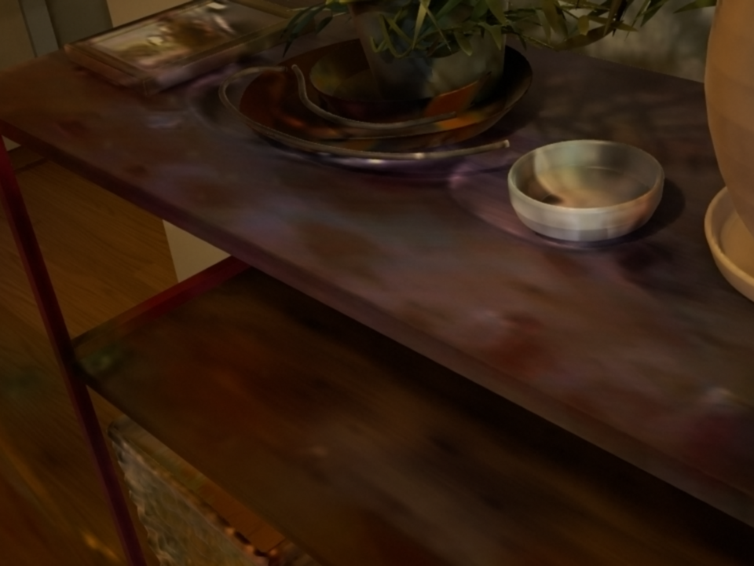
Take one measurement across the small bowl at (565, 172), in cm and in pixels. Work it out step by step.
True size ≈ 8.7 cm
Edges: (508, 191), (662, 191)
Size in the image = 662 - 508 = 154 px
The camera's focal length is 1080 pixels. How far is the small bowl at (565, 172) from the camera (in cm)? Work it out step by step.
Distance from the camera = focal length * true size / size in the image = 1080 * 8.7 / 154 = 61.0 cm
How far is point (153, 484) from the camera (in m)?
1.092
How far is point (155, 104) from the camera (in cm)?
87.6
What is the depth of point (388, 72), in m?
0.783
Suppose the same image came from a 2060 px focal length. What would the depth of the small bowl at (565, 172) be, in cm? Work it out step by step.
Distance from the camera = focal length * true size / size in the image = 2060 * 8.7 / 154 = 116.4 cm
